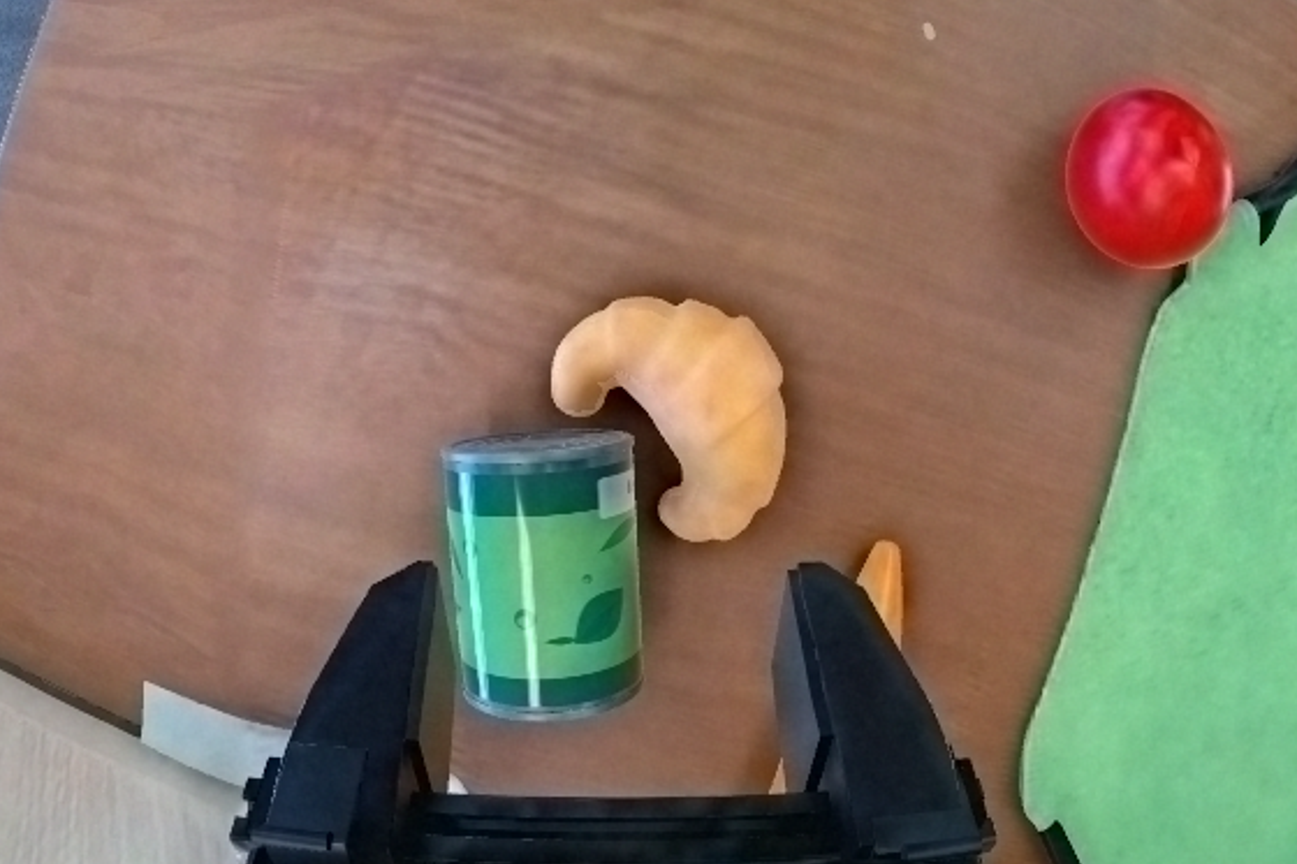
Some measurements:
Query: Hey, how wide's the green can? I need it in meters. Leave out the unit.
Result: 0.042
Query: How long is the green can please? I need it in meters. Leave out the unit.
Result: 0.069
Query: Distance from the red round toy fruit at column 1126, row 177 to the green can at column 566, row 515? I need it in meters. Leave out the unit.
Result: 0.152
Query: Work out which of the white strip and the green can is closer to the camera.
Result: green can
